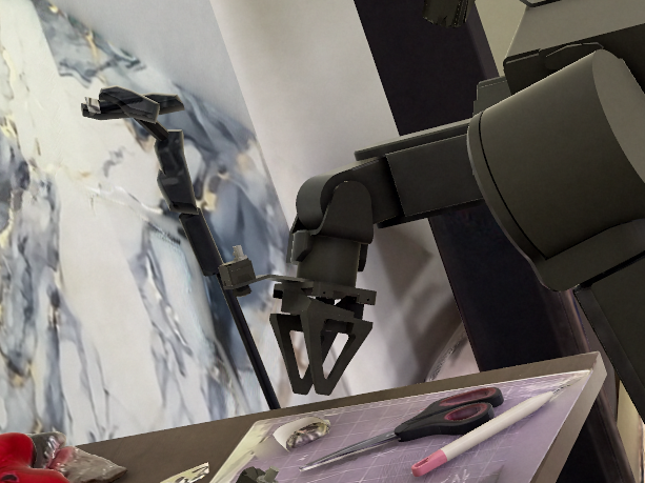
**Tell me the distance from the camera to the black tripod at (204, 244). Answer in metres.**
about 3.51 m

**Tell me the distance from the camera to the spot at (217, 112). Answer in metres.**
about 4.09 m

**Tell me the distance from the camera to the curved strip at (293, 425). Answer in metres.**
about 3.02 m

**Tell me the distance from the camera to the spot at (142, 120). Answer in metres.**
about 3.45 m

